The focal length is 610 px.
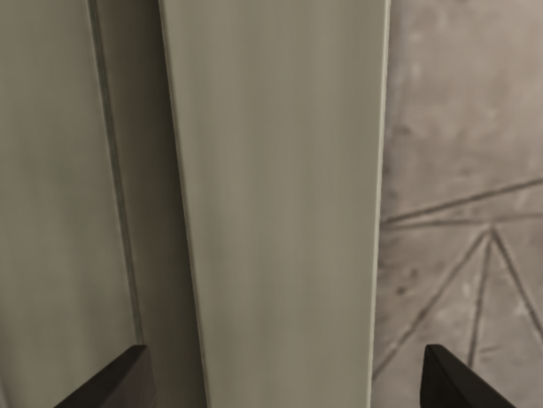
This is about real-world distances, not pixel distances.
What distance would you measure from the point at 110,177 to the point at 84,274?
0.025 meters

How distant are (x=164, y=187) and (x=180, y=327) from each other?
0.121ft

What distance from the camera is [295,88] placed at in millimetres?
110

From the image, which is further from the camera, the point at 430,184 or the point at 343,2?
the point at 430,184

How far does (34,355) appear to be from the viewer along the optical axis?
0.148 m

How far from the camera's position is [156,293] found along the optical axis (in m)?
0.141

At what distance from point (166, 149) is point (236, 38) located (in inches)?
1.19

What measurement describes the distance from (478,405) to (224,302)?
0.061m

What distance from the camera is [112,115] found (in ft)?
0.399

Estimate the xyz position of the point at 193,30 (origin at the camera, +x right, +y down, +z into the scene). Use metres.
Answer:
(-0.013, -0.029, 0.105)

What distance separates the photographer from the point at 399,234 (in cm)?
14.8

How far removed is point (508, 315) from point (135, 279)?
0.096 metres

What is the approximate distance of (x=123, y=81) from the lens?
118 mm

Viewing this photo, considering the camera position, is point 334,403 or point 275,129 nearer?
point 275,129

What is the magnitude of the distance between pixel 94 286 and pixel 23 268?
0.016m

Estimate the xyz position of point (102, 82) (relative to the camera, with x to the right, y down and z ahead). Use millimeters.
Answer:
(-33, -24, 120)

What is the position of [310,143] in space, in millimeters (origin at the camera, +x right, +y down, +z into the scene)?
(7, -11, 115)

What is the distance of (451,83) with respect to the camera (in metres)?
0.132

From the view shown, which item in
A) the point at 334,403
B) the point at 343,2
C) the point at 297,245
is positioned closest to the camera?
the point at 343,2

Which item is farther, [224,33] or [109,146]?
[109,146]

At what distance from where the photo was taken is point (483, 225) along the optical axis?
0.485ft

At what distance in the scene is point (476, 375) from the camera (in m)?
0.094

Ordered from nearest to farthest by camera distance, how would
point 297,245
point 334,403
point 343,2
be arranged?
1. point 343,2
2. point 297,245
3. point 334,403
